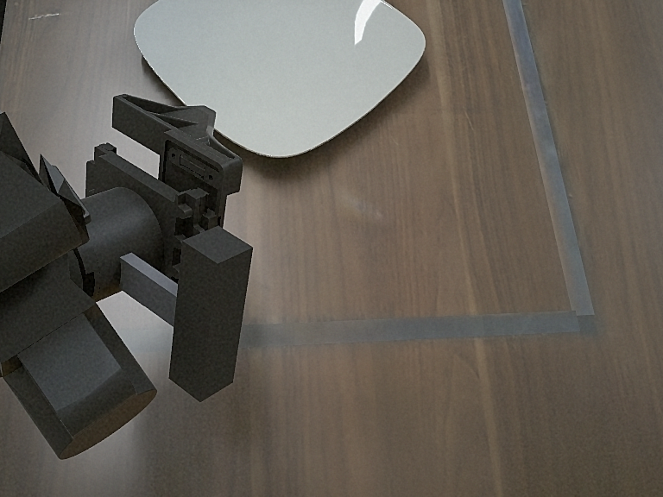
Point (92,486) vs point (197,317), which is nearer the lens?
point (197,317)
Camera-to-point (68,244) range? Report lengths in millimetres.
379
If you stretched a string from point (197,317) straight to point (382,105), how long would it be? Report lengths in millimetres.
380
